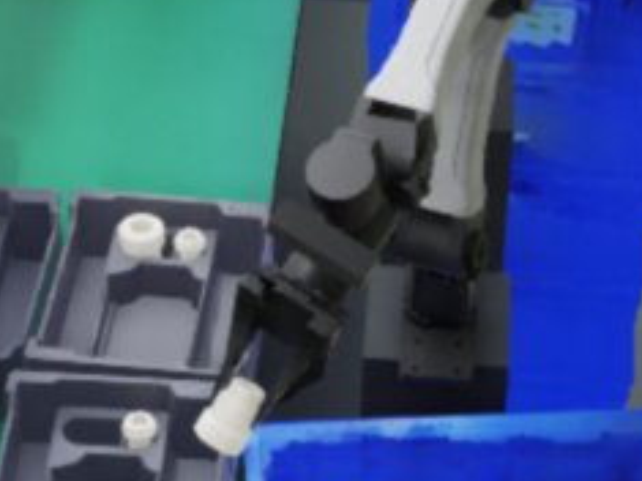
Pixel 80,271 vs the white fitting at pixel 225,430, which is nearer the lens? -> white fitting at pixel 225,430
Can you tell if pixel 36,455 is more than 1.6m away from the camera? (Y/N) -> Y
whats closer to the camera pixel 255,397 or pixel 137,293 -> pixel 255,397
Kindly provide the distance between the white fitting at pixel 225,430 and pixel 419,296. (Unit: m) Leave out the unit. -> 0.41
In the actual world, pixel 255,397 is how far from pixel 36,455 in m? Leave out the unit. -> 0.30
